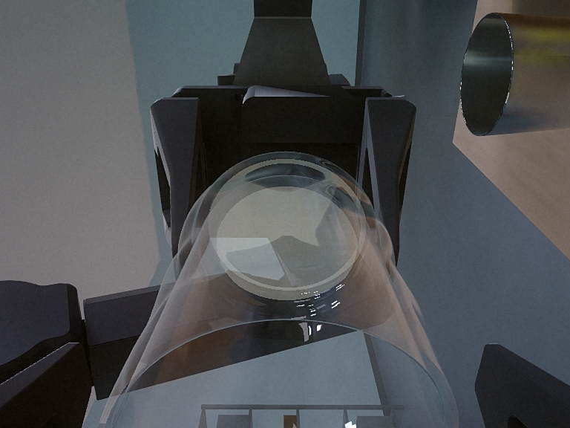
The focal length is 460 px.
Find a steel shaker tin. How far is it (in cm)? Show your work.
Location: (530, 73)
Endpoints: (556, 17), (556, 130)
Size in pixels = 130 − 17 = 113 px
True size ≈ 7.2 cm
Depth = focal length × true size ÷ size in pixels = 460 × 7.2 ÷ 113 = 29.3 cm
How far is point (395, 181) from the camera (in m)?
0.156
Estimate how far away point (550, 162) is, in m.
0.522
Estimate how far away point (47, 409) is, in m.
0.088
